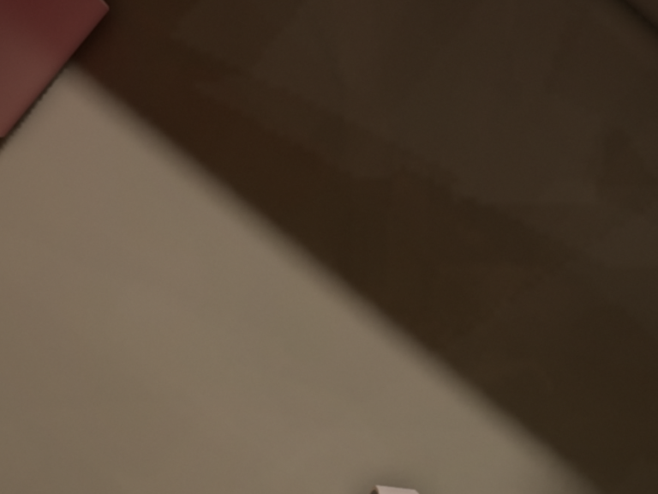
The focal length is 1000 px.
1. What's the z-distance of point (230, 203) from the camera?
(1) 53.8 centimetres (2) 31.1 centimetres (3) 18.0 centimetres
2
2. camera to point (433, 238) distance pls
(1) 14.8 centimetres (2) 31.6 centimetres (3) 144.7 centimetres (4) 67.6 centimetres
2
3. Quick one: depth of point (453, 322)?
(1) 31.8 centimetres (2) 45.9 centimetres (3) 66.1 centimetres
1
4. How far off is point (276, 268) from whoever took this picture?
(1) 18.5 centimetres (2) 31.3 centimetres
2
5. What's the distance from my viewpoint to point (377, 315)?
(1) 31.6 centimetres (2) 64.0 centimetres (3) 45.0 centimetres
1
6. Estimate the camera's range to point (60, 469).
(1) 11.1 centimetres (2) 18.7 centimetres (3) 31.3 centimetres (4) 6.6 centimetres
3
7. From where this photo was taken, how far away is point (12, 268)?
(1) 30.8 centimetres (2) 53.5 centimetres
1
